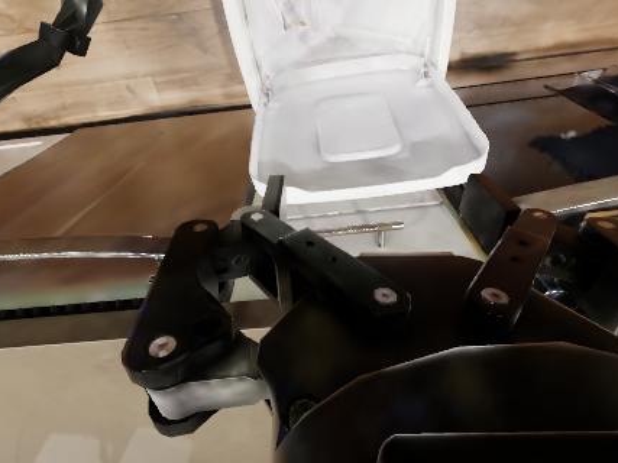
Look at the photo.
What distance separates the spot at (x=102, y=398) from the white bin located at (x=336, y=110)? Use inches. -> 18.9 inches.
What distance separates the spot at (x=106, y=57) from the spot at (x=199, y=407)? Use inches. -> 48.3 inches.
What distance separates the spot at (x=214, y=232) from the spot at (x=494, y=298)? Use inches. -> 3.2 inches.
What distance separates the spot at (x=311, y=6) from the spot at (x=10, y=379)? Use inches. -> 30.1 inches.
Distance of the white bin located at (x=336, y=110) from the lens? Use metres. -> 0.477 metres.
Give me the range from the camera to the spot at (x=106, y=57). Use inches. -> 39.3 inches.
